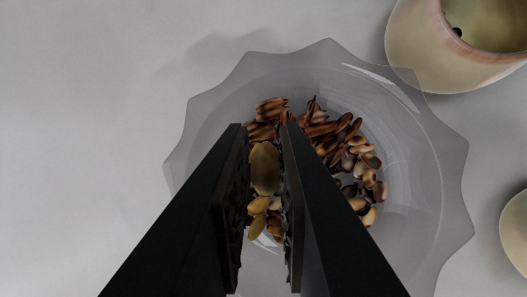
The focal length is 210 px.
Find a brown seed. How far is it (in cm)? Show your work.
Pixel: (359, 120)
Edge pixels: (345, 144), (361, 117)
Size in pixels = sqrt((361 - 345)**2 + (144 - 117)**2) = 31 px
True size ~ 2.2 cm
Depth = focal length * true size / size in pixels = 210 * 2.2 / 31 = 14.9 cm
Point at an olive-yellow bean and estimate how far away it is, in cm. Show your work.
Pixel: (257, 222)
Edge pixels: (249, 239), (265, 212)
Size in pixels = sqrt((265 - 249)**2 + (239 - 212)**2) = 31 px
True size ~ 2.4 cm
Depth = focal length * true size / size in pixels = 210 * 2.4 / 31 = 16.3 cm
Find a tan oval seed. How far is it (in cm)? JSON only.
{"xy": [371, 146], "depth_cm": 15.0}
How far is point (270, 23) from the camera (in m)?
0.18
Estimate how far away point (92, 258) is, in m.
0.22
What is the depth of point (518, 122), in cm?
15.1
